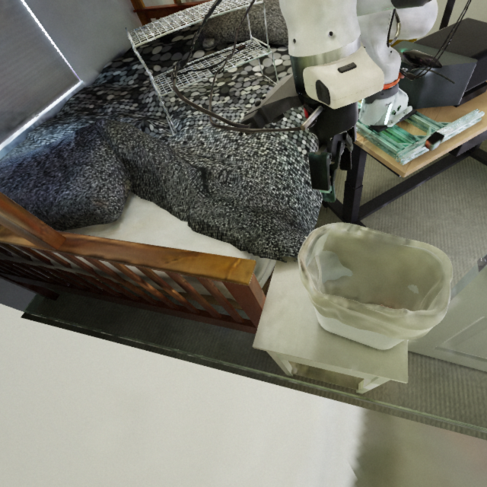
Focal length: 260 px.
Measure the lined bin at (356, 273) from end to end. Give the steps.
Physical size ≈ 25.9 cm
Endpoints: (299, 269), (448, 308)
Size in the image = √((448 − 299)² + (308 − 269)²) = 154 px
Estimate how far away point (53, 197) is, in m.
0.948
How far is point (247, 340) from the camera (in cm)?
140.8
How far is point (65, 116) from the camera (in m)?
1.542
